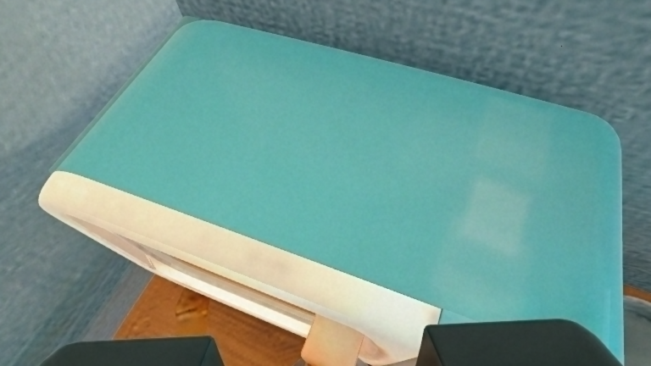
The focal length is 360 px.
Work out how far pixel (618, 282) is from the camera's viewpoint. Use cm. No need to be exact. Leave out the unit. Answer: 10
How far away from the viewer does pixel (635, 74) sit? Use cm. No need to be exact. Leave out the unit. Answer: 13
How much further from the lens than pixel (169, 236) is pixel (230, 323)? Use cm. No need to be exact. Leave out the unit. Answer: 13
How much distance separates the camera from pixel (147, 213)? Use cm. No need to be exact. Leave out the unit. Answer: 11
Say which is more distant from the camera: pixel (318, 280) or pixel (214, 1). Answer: pixel (214, 1)
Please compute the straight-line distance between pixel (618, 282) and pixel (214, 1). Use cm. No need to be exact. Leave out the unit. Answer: 20
